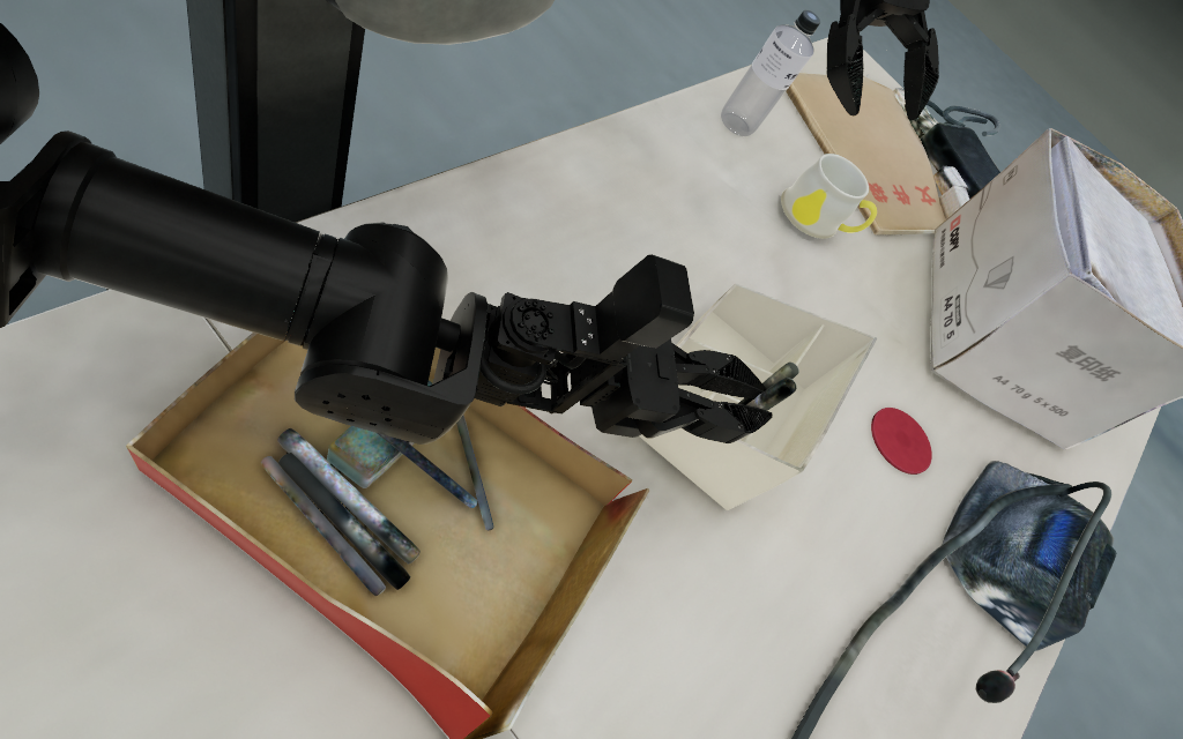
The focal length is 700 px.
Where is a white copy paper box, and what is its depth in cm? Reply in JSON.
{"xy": [1095, 306], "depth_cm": 82.0}
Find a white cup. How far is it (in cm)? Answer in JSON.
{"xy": [818, 201], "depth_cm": 98.0}
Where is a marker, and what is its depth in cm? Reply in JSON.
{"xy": [403, 545], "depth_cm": 57.5}
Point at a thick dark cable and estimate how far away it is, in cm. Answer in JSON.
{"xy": [803, 728], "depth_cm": 63.7}
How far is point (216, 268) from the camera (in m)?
0.403
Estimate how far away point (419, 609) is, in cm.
57.0
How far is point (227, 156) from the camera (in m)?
0.794
